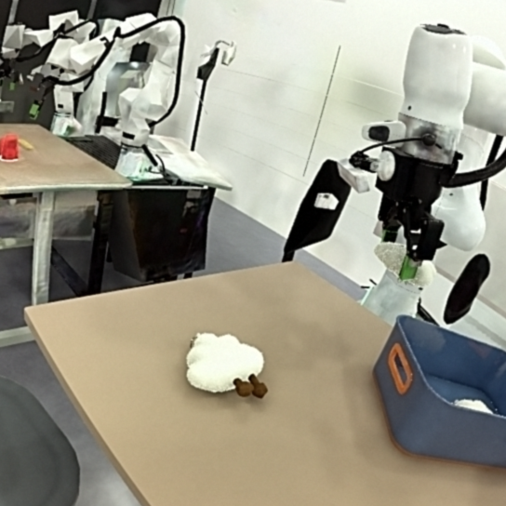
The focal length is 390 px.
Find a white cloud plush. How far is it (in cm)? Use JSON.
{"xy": [215, 373], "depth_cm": 42.5}
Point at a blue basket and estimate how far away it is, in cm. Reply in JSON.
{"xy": [446, 431], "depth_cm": 38.0}
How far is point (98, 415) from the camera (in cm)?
37.4
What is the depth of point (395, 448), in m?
0.420
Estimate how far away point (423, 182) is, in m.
0.431
